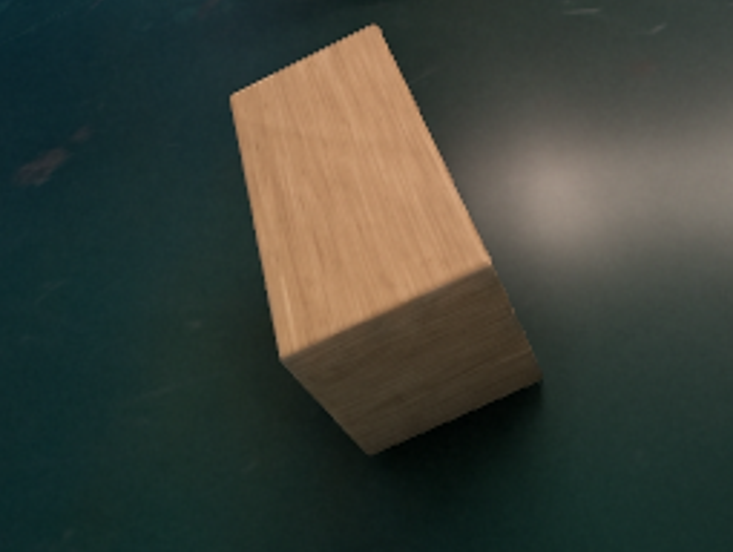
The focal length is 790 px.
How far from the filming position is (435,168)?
0.106m

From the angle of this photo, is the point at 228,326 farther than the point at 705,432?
Yes

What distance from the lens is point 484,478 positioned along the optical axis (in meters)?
0.111

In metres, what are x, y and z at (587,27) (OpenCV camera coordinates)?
(0.045, -0.050, 0.156)

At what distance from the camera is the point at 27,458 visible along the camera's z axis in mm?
147

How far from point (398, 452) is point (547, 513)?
0.078 feet

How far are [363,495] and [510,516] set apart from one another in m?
0.022

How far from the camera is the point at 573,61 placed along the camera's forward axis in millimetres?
151

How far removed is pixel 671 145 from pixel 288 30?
10.6 centimetres

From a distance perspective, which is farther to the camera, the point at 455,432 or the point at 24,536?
the point at 24,536

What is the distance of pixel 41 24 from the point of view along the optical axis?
10.16 inches

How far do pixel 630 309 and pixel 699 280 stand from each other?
0.035 ft

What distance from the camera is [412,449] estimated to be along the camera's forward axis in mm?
117

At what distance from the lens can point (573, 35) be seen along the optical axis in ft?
0.511

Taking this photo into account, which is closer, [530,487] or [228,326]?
[530,487]

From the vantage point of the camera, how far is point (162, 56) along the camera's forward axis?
0.705 ft

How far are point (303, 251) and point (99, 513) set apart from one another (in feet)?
0.199

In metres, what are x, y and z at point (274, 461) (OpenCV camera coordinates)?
(-0.014, 0.029, 0.126)

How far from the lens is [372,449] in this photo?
117 millimetres

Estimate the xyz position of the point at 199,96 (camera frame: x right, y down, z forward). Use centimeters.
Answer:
(-4.1, -4.5, 19.6)
